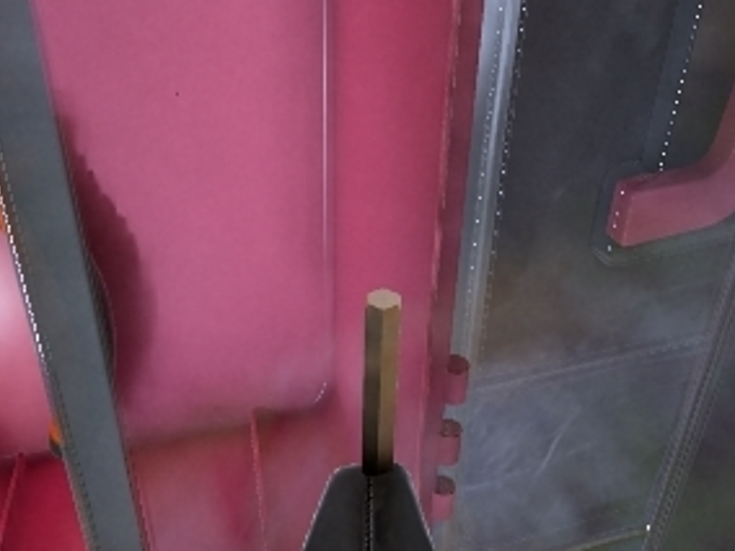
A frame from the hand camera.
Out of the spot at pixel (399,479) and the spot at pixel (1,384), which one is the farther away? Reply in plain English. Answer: Between the spot at pixel (399,479) and the spot at pixel (1,384), the object deeper in the scene is the spot at pixel (1,384).
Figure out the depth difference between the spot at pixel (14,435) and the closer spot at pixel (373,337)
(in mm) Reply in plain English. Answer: Seen from the camera, the spot at pixel (14,435) lies further off than the spot at pixel (373,337) by about 132 mm.
